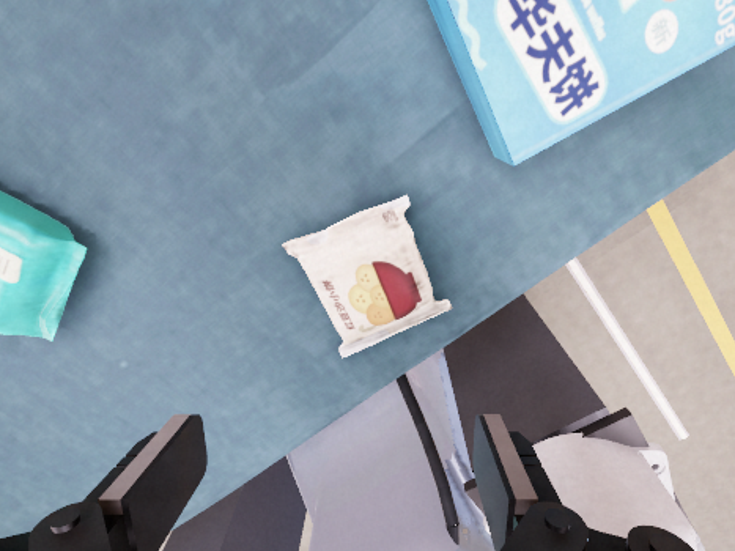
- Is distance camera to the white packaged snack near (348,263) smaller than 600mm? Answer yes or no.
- Yes
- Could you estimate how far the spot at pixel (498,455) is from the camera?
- Its depth is about 104mm.
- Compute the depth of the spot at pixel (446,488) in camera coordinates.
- 444mm or so.
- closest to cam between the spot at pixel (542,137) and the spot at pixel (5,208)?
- It's the spot at pixel (542,137).
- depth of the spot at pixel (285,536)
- Depth: 646mm.
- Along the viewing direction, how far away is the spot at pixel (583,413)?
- I'd estimate 373mm.
